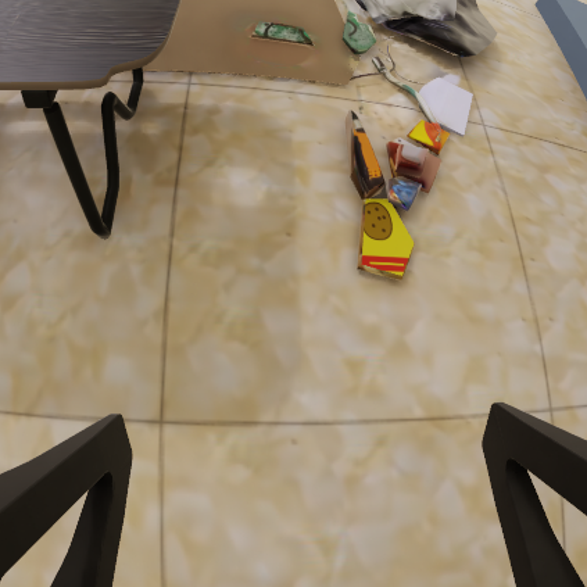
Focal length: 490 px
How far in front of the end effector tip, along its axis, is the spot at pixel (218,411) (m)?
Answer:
0.310 m.
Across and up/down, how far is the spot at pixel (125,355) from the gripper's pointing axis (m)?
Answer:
Left: 0.178 m and down: 0.189 m.
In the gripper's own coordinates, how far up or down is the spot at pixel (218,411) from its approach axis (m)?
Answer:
Down: 0.239 m.
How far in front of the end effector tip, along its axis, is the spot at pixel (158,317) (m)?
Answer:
0.376 m.
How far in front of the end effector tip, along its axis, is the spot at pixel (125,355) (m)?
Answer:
0.338 m.
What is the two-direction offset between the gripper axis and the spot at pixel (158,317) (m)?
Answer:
Left: 0.145 m and down: 0.162 m.
